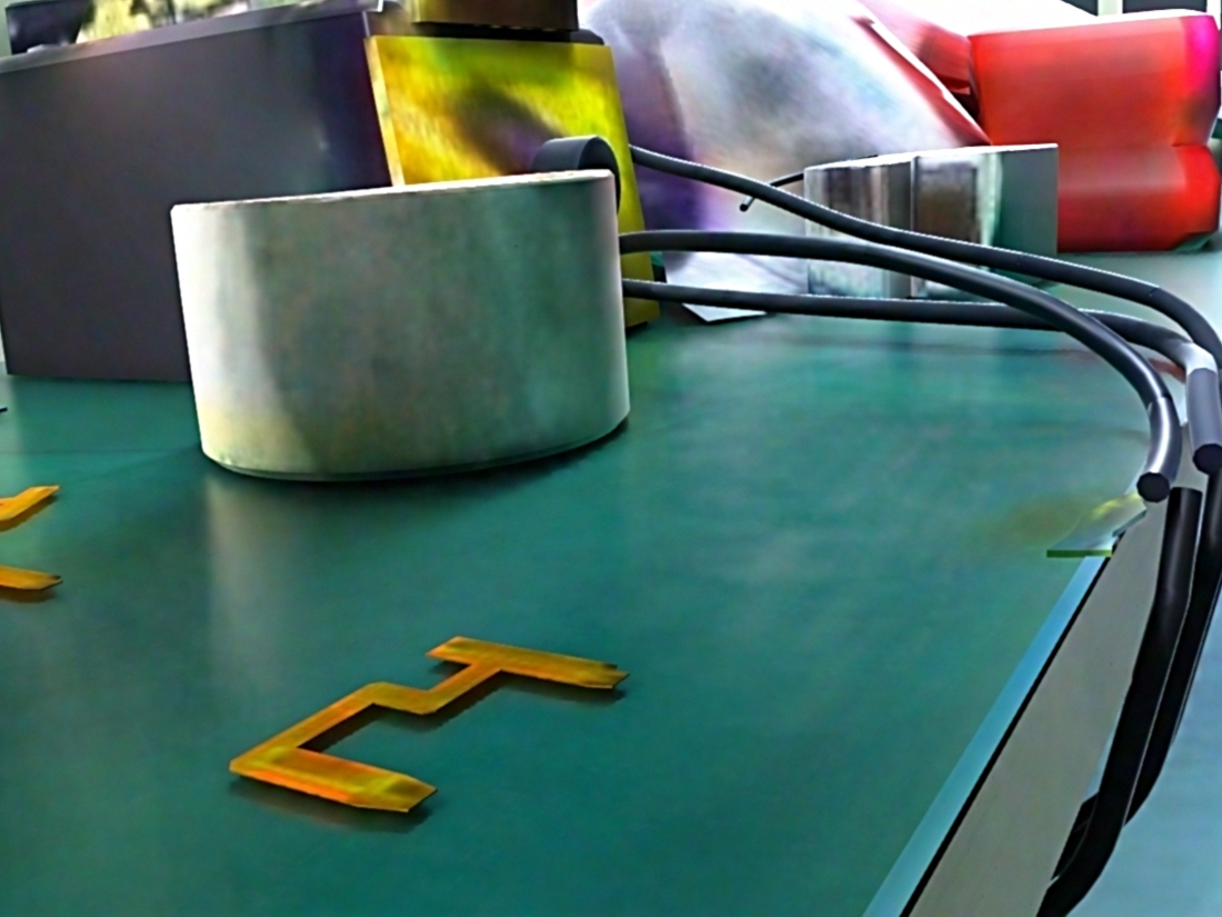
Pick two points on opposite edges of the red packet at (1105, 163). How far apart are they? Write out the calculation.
Real size ≈ 9.5 cm
Edge pixels: (1092, 18), (1113, 252)
Size in the image = √((1113 - 1092)² + (252 - 18)²) = 235 px
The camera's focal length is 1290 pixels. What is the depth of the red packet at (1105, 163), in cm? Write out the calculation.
Depth = focal length · real size / size in the image = 1290 · 9.5 / 235 = 52.1 cm
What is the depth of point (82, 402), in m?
0.332
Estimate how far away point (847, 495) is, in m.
0.202
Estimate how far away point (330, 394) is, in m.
0.224
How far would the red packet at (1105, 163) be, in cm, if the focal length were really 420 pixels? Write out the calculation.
Depth = focal length · real size / size in the image = 420 · 9.5 / 235 = 17.0 cm
